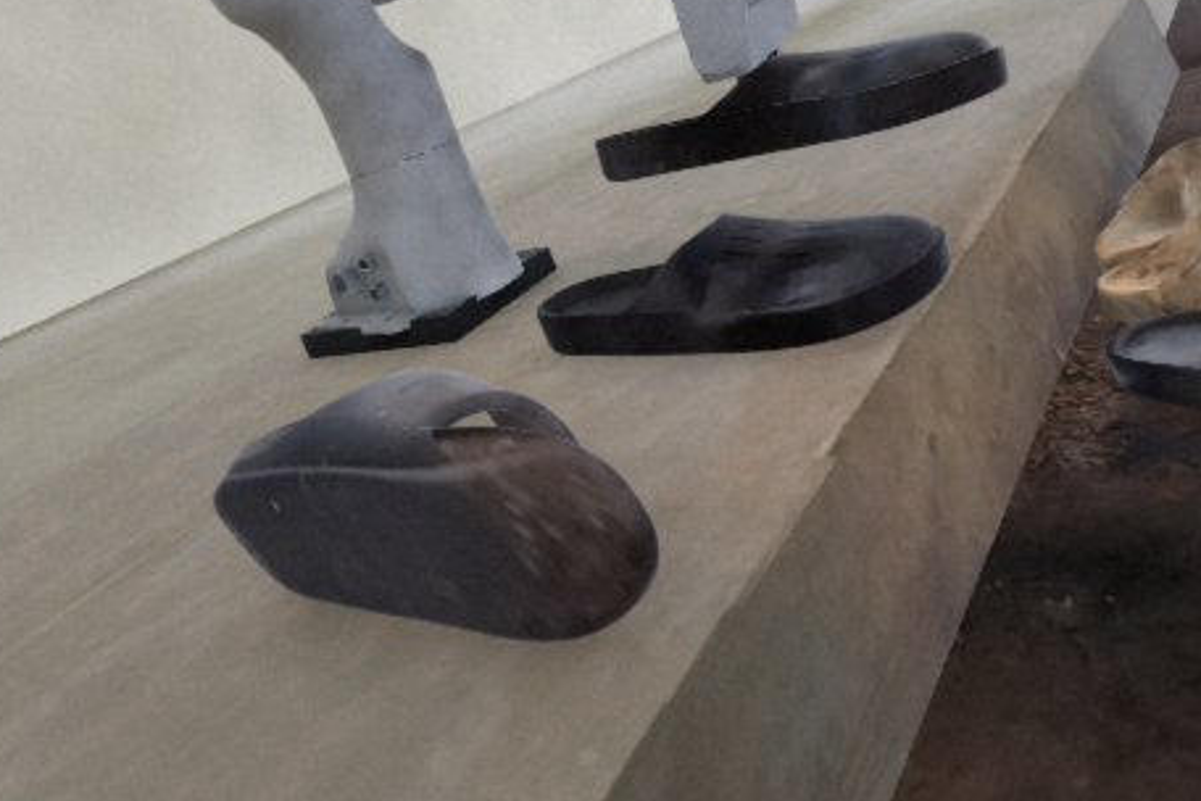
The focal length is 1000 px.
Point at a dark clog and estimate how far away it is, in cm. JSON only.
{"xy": [809, 93], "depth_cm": 65.7}
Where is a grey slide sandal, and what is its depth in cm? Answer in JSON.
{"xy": [488, 504], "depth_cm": 37.0}
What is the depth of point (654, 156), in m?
0.737
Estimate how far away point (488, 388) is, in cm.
41.0
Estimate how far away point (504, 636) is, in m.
0.415
